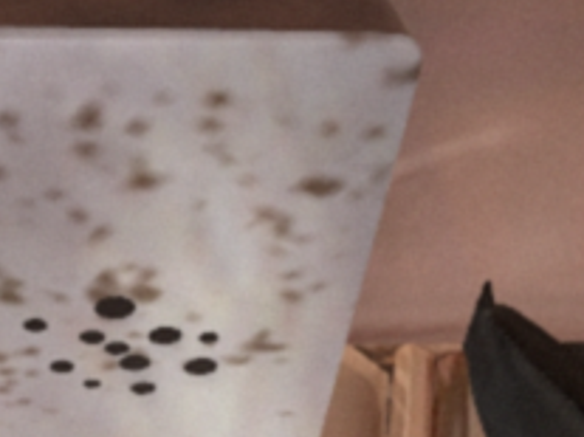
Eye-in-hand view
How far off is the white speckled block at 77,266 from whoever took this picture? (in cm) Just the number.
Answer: 8.6
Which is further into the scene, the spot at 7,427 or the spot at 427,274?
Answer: spot at 427,274
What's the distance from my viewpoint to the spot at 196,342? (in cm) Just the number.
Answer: 10.6
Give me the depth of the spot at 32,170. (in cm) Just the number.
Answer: 7.1
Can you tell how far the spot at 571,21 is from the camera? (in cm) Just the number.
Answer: 11.8
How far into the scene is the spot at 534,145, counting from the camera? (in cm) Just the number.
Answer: 14.2
